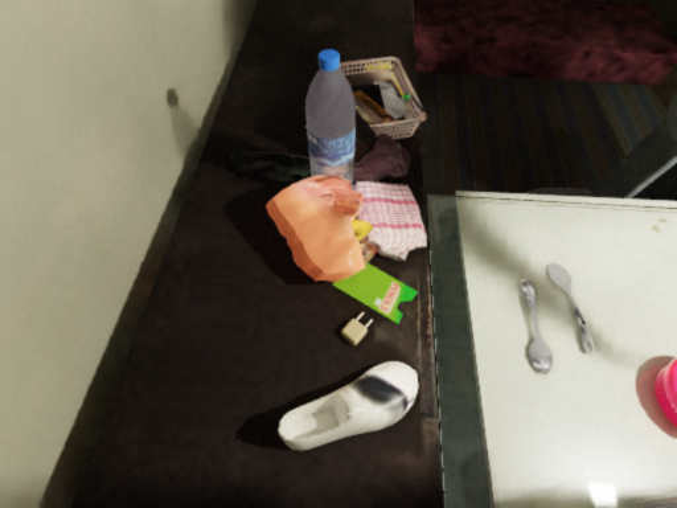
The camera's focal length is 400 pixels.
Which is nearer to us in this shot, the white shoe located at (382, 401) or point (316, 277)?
white shoe located at (382, 401)
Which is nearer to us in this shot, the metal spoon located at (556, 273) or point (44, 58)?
point (44, 58)
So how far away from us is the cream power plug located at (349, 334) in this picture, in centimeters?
64.1
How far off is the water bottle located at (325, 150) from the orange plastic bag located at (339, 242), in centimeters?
15.7
